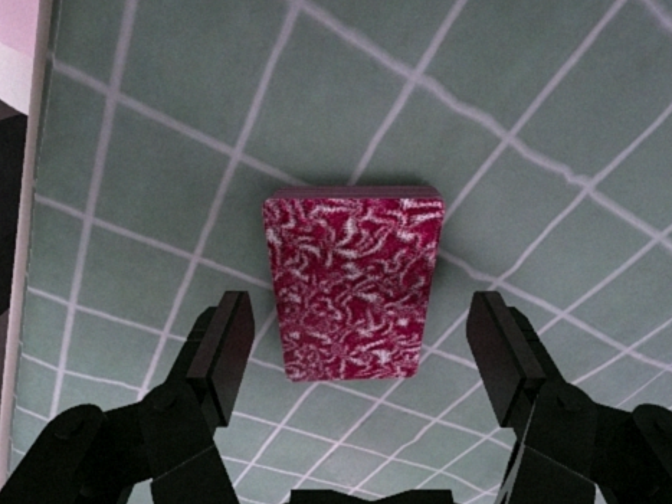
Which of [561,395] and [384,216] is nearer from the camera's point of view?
[561,395]

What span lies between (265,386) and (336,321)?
76 mm

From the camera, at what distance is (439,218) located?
11.3cm

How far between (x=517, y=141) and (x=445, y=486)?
9.51 inches

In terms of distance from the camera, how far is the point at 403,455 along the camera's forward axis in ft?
0.75

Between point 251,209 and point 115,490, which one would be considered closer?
point 115,490

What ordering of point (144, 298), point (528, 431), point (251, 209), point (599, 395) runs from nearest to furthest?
1. point (528, 431)
2. point (251, 209)
3. point (144, 298)
4. point (599, 395)

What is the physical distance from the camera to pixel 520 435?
9.1cm

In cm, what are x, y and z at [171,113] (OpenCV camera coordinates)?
(-5.0, -4.3, 11.2)

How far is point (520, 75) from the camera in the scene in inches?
4.21

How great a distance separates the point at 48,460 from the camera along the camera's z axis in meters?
0.07

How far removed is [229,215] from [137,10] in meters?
0.06

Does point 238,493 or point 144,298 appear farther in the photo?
point 238,493

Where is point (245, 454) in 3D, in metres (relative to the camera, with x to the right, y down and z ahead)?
(-0.057, 0.128, 0.227)

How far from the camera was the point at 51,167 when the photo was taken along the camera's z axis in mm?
123

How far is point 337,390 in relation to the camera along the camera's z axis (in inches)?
7.55

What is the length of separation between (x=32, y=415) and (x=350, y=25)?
251 millimetres

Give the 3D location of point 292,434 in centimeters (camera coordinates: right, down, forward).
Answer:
(-2.6, 11.0, 21.5)

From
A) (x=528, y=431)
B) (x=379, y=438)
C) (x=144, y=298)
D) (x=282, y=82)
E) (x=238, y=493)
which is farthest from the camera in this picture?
(x=238, y=493)

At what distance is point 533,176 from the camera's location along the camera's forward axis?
0.12m

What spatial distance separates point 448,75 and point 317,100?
0.132 feet

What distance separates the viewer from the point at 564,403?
0.08 m

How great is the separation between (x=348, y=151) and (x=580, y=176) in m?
0.08
